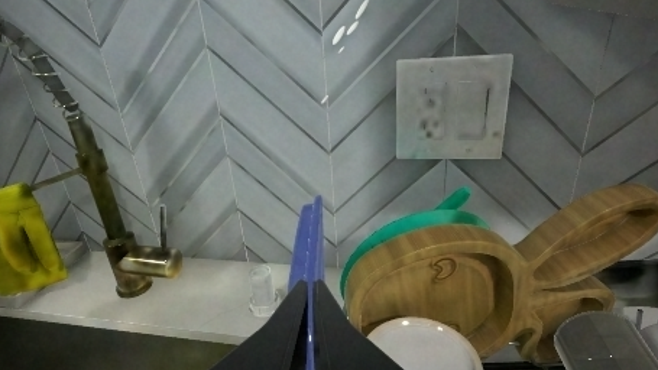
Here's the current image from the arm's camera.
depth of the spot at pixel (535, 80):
444 millimeters
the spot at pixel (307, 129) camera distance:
515 millimeters
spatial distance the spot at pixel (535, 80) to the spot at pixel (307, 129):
268 millimeters
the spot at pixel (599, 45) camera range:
419 millimeters
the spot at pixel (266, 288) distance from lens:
517 millimeters
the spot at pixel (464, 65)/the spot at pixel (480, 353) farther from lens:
the spot at pixel (464, 65)
